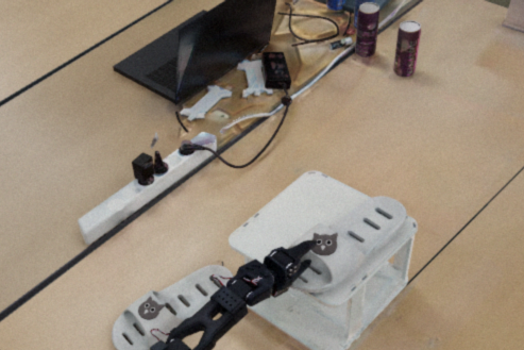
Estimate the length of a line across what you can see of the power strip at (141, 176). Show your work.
True size ≈ 9.7 cm
Edge pixels: (131, 163), (156, 197)
Size in the image = sqrt((156 - 131)^2 + (197 - 163)^2) = 42 px
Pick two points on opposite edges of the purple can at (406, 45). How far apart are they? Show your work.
True size ≈ 13.9 cm
Edge pixels: (403, 77), (410, 20)
Size in the image = sqrt((410 - 403)^2 + (77 - 20)^2) = 57 px
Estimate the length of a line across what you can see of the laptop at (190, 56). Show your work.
True size ≈ 40.1 cm
Edge pixels: (143, 86), (276, 3)
Size in the image = sqrt((276 - 143)^2 + (86 - 3)^2) = 157 px
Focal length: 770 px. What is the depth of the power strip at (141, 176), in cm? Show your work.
Distance = focal length * true size / size in the image = 770 * 9.7 / 42 = 177.8 cm
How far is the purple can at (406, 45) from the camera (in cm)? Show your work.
Distance = focal length * true size / size in the image = 770 * 13.9 / 57 = 187.8 cm
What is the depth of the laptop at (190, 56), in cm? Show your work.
Distance = focal length * true size / size in the image = 770 * 40.1 / 157 = 196.7 cm
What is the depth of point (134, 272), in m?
1.579
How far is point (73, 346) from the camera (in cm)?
146.8
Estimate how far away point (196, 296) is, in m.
1.500
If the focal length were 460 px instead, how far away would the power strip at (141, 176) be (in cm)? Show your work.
Distance = focal length * true size / size in the image = 460 * 9.7 / 42 = 106.2 cm
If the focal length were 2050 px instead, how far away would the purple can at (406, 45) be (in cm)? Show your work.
Distance = focal length * true size / size in the image = 2050 * 13.9 / 57 = 499.9 cm
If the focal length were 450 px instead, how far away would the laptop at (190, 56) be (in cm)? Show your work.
Distance = focal length * true size / size in the image = 450 * 40.1 / 157 = 114.9 cm
